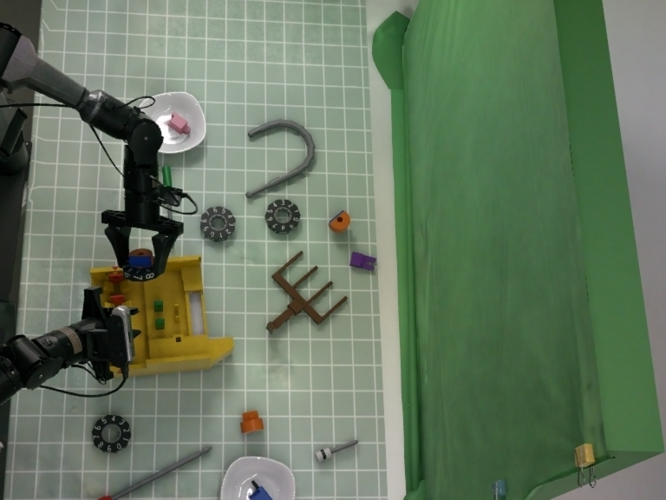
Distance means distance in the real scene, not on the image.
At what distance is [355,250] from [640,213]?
59.0cm

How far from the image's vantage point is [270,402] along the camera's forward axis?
200.4cm

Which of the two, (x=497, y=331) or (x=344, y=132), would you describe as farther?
(x=344, y=132)

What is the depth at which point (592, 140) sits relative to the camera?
132.4cm

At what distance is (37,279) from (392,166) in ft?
2.33

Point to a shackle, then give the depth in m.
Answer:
(261, 128), 2.171 m

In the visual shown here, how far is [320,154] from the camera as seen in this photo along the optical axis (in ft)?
7.17

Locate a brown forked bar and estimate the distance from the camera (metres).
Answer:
(300, 305), 2.060 metres

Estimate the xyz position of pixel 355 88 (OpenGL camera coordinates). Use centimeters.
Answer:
(4.6, 32.3, -224.8)

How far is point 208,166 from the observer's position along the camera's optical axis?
2143 millimetres

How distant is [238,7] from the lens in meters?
2.27

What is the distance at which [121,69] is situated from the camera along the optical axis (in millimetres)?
2187

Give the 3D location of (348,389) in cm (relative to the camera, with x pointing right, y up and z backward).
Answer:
(2.8, -25.3, -203.3)

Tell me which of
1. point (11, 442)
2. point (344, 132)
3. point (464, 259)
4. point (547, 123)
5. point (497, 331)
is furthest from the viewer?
point (344, 132)

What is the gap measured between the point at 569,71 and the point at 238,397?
922 millimetres

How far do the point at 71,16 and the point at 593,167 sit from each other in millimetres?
1273

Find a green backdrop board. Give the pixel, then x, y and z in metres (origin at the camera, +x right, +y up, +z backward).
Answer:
[511, 358], at (0.240, -0.146, -1.504)

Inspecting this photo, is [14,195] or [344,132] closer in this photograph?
[14,195]

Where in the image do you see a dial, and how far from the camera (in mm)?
(147, 275), 1856 mm

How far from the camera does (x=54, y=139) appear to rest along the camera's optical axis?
2116 mm

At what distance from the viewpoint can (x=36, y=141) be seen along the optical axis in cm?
211.0
